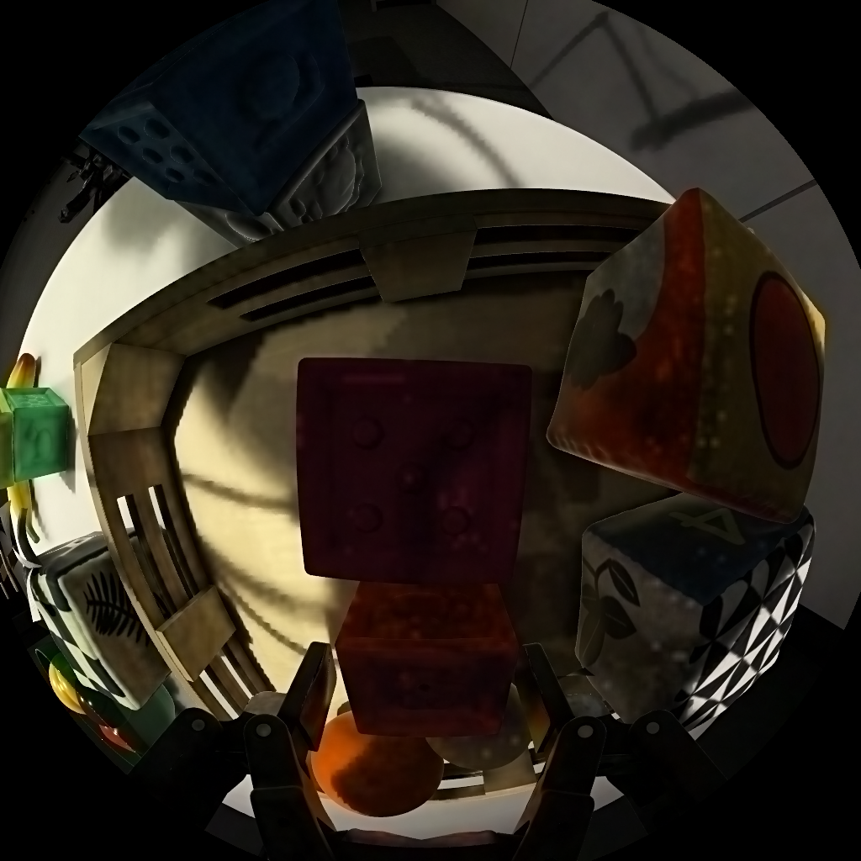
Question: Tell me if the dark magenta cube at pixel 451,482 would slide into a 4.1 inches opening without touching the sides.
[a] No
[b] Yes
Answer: [b]

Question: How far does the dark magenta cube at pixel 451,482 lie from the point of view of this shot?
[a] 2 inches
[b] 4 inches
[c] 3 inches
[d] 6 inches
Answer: [c]

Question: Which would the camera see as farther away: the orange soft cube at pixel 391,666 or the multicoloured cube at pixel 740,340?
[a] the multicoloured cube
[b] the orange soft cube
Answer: [b]

